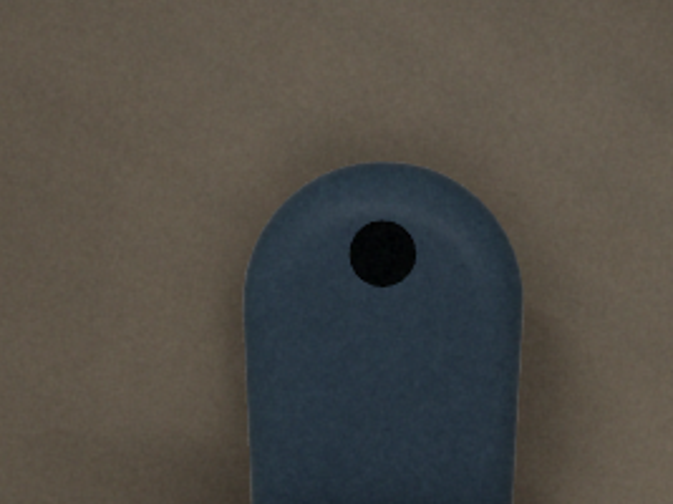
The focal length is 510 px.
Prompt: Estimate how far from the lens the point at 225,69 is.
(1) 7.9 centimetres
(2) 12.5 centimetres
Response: (1) 7.9 centimetres

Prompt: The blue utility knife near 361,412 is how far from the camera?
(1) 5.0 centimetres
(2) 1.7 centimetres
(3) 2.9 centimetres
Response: (1) 5.0 centimetres

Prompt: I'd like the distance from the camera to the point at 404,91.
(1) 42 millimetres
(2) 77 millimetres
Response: (2) 77 millimetres

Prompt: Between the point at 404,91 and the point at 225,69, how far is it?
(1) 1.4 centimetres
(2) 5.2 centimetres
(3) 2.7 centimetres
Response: (3) 2.7 centimetres

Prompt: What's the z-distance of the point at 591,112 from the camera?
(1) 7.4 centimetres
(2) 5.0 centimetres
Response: (1) 7.4 centimetres

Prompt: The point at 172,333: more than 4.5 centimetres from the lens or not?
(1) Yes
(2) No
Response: (1) Yes

